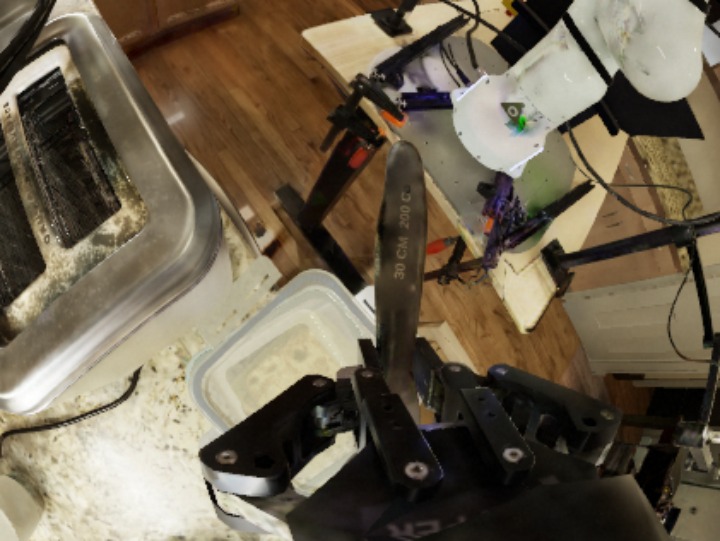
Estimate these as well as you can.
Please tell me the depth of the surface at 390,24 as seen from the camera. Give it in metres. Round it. 0.54 metres from the camera.
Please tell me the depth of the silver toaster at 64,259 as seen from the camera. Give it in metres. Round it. 0.12 metres from the camera.
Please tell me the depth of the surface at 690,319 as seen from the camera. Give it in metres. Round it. 1.09 metres from the camera.
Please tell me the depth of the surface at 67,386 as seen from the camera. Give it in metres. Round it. 0.11 metres from the camera.
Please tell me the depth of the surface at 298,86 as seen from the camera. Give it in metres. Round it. 1.43 metres from the camera.
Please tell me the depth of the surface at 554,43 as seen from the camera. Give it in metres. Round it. 0.29 metres from the camera.
